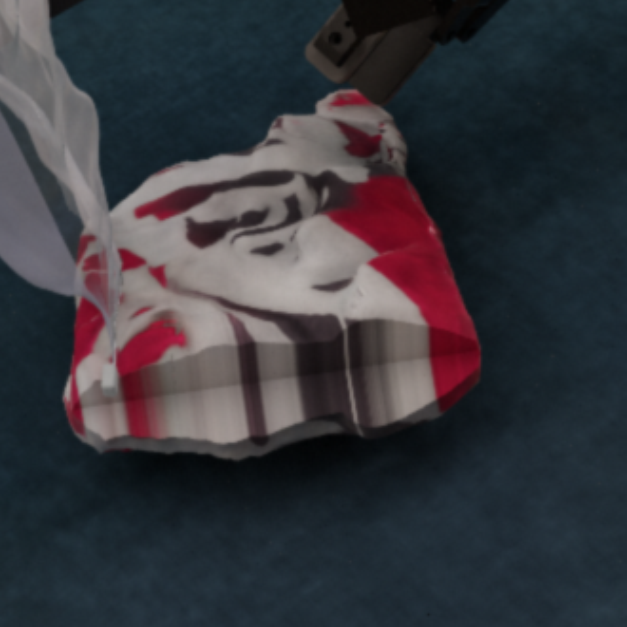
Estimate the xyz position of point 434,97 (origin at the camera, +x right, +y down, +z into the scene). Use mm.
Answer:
(58, -103, 1228)

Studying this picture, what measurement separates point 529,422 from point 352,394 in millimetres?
93

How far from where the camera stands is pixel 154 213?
111.9 cm

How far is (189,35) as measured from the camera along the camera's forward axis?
1259 millimetres

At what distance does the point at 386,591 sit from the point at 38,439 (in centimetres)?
17.0

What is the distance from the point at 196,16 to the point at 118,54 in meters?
0.045

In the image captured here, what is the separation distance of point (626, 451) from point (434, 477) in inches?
3.28

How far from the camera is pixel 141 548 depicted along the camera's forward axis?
1072 mm

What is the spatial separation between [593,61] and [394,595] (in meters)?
0.319

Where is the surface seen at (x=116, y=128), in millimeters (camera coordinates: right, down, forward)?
(-94, -88, 1222)

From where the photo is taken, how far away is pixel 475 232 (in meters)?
1.174

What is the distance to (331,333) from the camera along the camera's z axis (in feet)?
3.434

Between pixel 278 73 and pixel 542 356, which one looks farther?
pixel 278 73

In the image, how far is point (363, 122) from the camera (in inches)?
46.22

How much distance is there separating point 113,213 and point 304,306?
147 mm

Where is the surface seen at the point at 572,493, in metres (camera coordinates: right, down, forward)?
(0.110, 0.076, 1.083)

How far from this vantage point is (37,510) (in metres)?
1.086

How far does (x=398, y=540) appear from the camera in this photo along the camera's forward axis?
3.512 feet

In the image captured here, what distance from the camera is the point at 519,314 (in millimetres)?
1144
